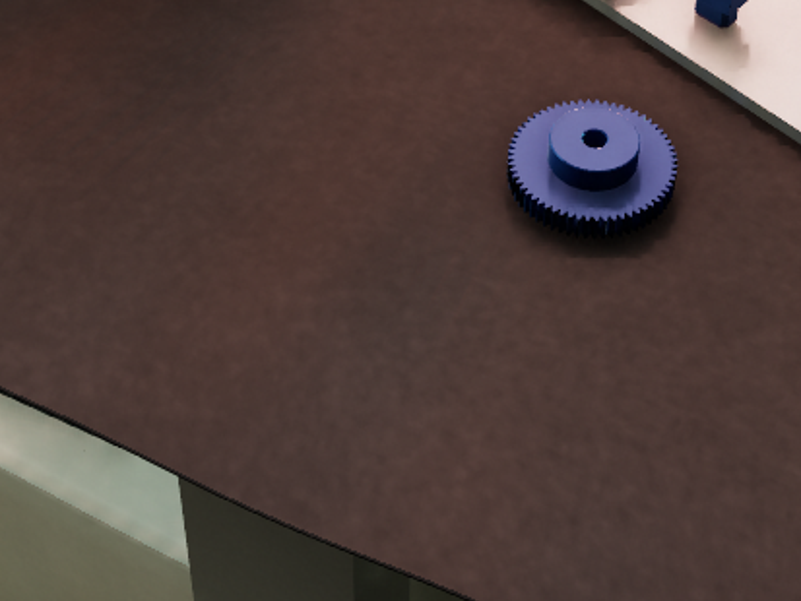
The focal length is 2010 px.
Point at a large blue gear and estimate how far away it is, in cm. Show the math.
Location: (592, 192)
Edges: (506, 168), (676, 168)
Size in pixels = 676 - 506 = 170 px
True size ≈ 6.3 cm
Depth = focal length · true size / size in pixels = 2010 · 6.3 / 170 = 74.5 cm
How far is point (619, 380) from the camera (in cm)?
68.6
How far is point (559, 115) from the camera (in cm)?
75.8
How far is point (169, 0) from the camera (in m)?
0.820
